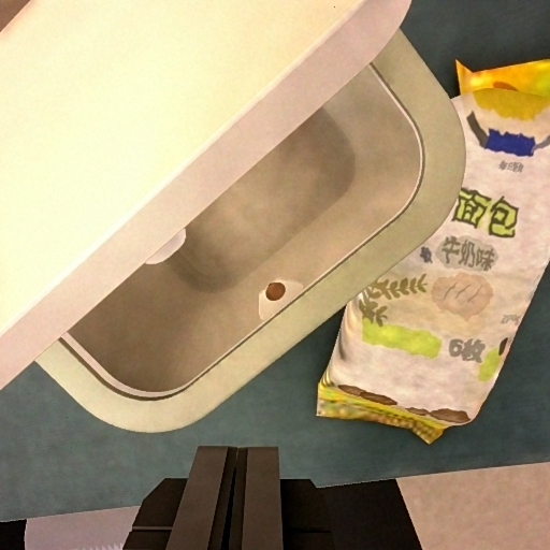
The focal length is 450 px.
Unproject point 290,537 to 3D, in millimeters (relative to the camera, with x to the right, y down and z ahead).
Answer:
(2, 36, 61)

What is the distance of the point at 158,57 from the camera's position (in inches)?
2.86

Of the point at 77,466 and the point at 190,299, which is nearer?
the point at 190,299

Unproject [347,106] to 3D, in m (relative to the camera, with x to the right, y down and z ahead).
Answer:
(0.033, -0.076, 0.206)

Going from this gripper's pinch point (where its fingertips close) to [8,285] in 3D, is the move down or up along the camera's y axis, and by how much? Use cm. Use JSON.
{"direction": "up", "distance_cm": 3.8}

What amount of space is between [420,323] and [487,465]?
142 millimetres

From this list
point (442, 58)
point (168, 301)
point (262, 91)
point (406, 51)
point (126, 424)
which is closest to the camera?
point (262, 91)

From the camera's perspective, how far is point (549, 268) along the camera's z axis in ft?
0.958

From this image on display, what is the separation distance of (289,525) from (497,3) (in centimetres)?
29.8

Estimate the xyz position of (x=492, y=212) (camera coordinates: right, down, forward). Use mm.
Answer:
(118, -34, 246)

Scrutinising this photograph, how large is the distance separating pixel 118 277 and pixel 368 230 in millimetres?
120

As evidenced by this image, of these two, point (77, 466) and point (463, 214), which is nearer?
point (463, 214)

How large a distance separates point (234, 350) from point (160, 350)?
6.7 centimetres

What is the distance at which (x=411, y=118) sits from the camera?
0.393 feet

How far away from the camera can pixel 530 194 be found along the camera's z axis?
0.244m

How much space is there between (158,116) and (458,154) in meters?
0.087

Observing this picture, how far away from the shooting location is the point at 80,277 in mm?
61

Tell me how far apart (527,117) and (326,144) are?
0.108m

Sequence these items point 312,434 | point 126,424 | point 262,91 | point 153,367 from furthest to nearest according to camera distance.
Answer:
point 312,434 > point 153,367 > point 126,424 > point 262,91

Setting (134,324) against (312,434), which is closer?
(134,324)

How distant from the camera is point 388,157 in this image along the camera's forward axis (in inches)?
7.46

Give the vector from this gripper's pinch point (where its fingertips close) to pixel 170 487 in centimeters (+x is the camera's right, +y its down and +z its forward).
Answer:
(-1.0, -0.7, -0.2)

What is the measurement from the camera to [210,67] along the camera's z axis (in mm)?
63

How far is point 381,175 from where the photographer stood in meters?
0.199

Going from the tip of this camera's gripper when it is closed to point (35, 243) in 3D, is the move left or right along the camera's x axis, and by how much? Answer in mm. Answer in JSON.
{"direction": "left", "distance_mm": 29}

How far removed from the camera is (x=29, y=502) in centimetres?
33.4

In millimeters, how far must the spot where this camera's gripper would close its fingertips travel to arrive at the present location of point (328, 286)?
70
